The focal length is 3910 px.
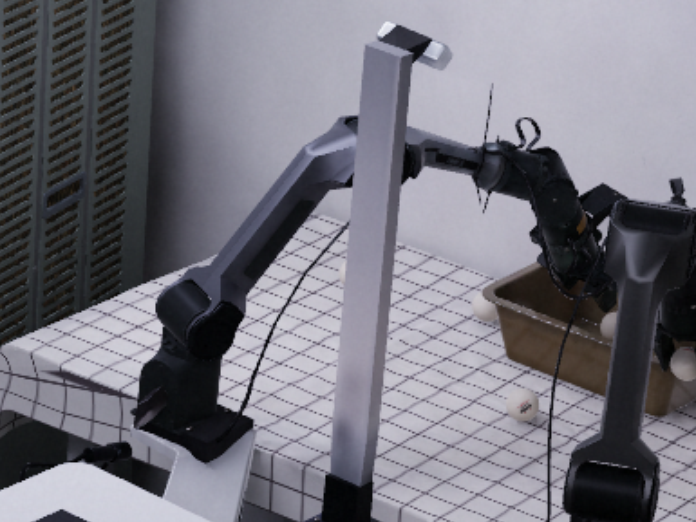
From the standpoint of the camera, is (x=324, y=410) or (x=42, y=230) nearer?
(x=324, y=410)

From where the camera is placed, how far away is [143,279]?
5.523 meters

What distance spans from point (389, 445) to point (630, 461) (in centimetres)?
51.3

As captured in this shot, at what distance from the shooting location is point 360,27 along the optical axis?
514.8 cm

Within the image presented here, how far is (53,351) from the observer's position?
4.830 meters

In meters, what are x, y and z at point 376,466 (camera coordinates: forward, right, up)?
(4.602, 0.034, -0.242)

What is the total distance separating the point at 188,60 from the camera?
17.567ft

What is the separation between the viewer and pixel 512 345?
4.871 meters

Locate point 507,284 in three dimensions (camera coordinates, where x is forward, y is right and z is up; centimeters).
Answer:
(488.6, 19.9, -2.9)

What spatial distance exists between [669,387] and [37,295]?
0.899 m

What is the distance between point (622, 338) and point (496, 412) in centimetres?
57.9

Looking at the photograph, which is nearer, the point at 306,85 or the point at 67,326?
the point at 67,326

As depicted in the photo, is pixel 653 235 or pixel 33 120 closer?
pixel 653 235

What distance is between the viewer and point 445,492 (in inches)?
179.22

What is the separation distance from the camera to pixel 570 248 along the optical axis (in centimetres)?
476.6

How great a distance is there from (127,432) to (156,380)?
0.729 feet

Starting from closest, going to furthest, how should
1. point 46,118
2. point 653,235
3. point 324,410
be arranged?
point 653,235
point 324,410
point 46,118

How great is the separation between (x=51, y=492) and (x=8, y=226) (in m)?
0.779

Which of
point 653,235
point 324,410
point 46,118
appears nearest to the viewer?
point 653,235

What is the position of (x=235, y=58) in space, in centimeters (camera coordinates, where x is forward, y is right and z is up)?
(530.0, -15.2, 27.4)

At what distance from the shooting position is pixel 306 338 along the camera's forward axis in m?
4.909

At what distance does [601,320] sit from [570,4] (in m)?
0.408

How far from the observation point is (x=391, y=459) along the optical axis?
15.157 feet
